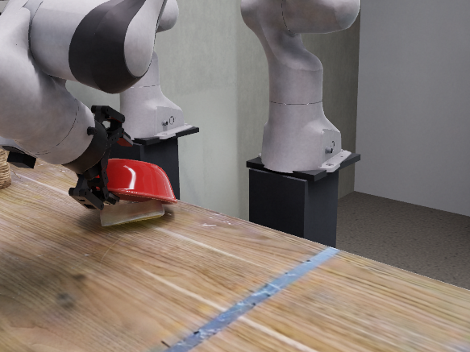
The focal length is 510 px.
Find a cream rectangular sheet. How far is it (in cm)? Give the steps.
Position in the image: (111, 213)
Opposite edges: (100, 216), (163, 208)
Apparent size = sqrt((163 - 100)^2 + (216 - 208)^2) = 64 px
Actual size: about 10.2 cm
Depth = focal length * actual size / apparent size = 510 * 10.2 / 64 = 81.3 cm
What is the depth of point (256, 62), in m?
2.578
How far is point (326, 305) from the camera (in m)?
0.578
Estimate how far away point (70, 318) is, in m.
0.563
